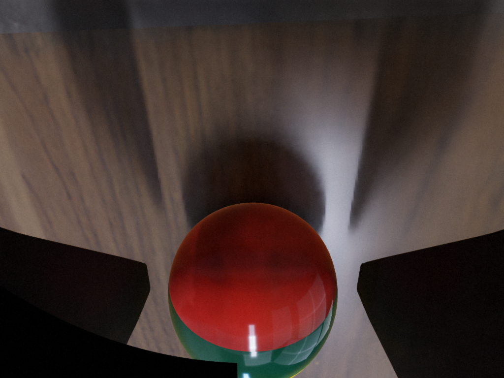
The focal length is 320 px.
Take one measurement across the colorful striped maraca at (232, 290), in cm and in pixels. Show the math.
Actual size ≈ 5.0 cm
Edge pixels: (167, 290), (337, 290)
Size in the image = 337 − 167 = 170 px
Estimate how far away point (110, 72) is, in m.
0.112
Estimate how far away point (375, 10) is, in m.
0.094
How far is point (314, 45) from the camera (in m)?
0.100
